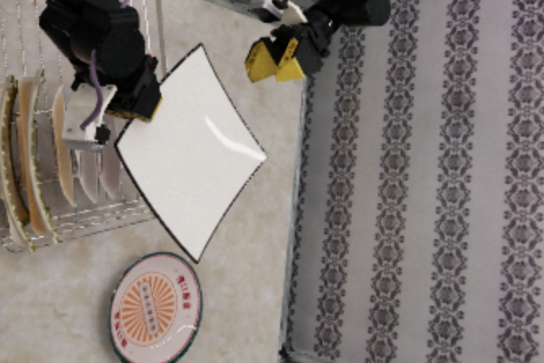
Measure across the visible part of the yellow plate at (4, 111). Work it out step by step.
Actual size ~ 20.5 cm
Edges: (2, 81), (19, 245)
Size in pixels = sqrt((19 - 2)**2 + (245 - 81)**2) = 165 px
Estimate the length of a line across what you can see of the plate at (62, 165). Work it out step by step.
Actual size ~ 15.4 cm
Edges: (57, 94), (68, 201)
Size in pixels = sqrt((68 - 57)**2 + (201 - 94)**2) = 108 px
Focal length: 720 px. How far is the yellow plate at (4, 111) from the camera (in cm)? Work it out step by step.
Depth = focal length * actual size / size in pixels = 720 * 20.5 / 165 = 89.5 cm
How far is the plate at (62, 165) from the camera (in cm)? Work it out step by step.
Depth = focal length * actual size / size in pixels = 720 * 15.4 / 108 = 102.7 cm
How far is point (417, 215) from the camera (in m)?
1.372
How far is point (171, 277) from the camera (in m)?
1.286
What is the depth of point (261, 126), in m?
1.474
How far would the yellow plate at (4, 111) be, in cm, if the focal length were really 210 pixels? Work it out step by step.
Depth = focal length * actual size / size in pixels = 210 * 20.5 / 165 = 26.1 cm
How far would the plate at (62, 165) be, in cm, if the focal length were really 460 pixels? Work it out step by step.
Depth = focal length * actual size / size in pixels = 460 * 15.4 / 108 = 65.6 cm
